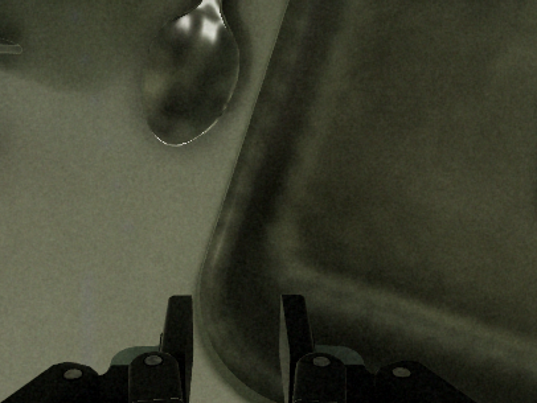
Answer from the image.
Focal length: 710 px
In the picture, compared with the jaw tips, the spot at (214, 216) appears higher.
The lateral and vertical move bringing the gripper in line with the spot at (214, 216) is 0.8 centimetres left and 0.5 centimetres up.
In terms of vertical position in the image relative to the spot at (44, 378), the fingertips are further up.
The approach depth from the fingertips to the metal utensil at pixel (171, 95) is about 8.8 centimetres.
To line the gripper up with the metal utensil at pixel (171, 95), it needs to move 2.5 centimetres left.
